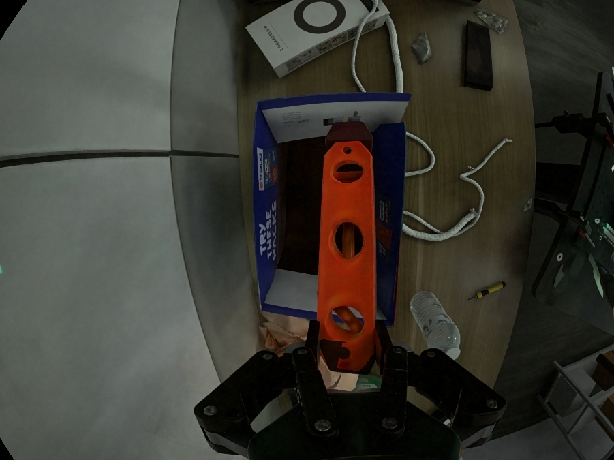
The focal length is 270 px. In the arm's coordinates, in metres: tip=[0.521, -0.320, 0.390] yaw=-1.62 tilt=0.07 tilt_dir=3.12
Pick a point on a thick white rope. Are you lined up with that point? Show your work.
Thick white rope: at (429, 238)
Where the gripper would land: (340, 226)
Offset right in the picture ≈ 0.175 m
Offset up in the picture ≈ -0.018 m
Picture right, in the arm's axes = (cos(yaw), sin(yaw)) = (cos(-1.62), sin(-1.62)) = (-0.049, -0.999)
Picture up, in the arm's axes = (-sin(yaw), cos(yaw)) = (0.999, -0.049)
Move = offset right · picture right + offset up · picture up = 0.175 · (-0.049, -0.999) + (-0.018) · (0.999, -0.049) = (-0.027, -0.174) m
Target = tip + move = (0.521, -0.320) + (-0.027, -0.174) = (0.494, -0.494) m
Distance to move = √((-0.027)² + (-0.174)²) = 0.176 m
Lined up (within 0.02 m)? 0.176 ≥ 0.02, so no
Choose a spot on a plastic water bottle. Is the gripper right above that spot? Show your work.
Plastic water bottle: at (435, 325)
Where the gripper would land: (340, 226)
Offset right in the picture ≈ 0.163 m
Offset up in the picture ≈ -0.142 m
Picture right, in the arm's axes = (cos(yaw), sin(yaw)) = (cos(-1.62), sin(-1.62)) = (-0.049, -0.999)
Picture up, in the arm's axes = (-sin(yaw), cos(yaw)) = (0.999, -0.049)
Move = offset right · picture right + offset up · picture up = 0.163 · (-0.049, -0.999) + (-0.142) · (0.999, -0.049) = (-0.150, -0.156) m
Target = tip + move = (0.521, -0.320) + (-0.150, -0.156) = (0.371, -0.476) m
Distance to move = √((-0.150)² + (-0.156)²) = 0.216 m
Lined up (within 0.02 m)? 0.216 ≥ 0.02, so no
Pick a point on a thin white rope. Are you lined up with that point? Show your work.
Thin white rope: at (357, 82)
Where the gripper would land: (340, 226)
Offset right in the picture ≈ 0.031 m
Offset up in the picture ≈ 0.275 m
Picture right, in the arm's axes = (cos(yaw), sin(yaw)) = (cos(-1.62), sin(-1.62)) = (-0.049, -0.999)
Picture up, in the arm's axes = (-sin(yaw), cos(yaw)) = (0.999, -0.049)
Move = offset right · picture right + offset up · picture up = 0.031 · (-0.049, -0.999) + 0.275 · (0.999, -0.049) = (0.273, -0.044) m
Target = tip + move = (0.521, -0.320) + (0.273, -0.044) = (0.794, -0.364) m
Distance to move = √(0.273² + (-0.044)²) = 0.277 m
Lined up (within 0.02 m)? 0.277 ≥ 0.02, so no
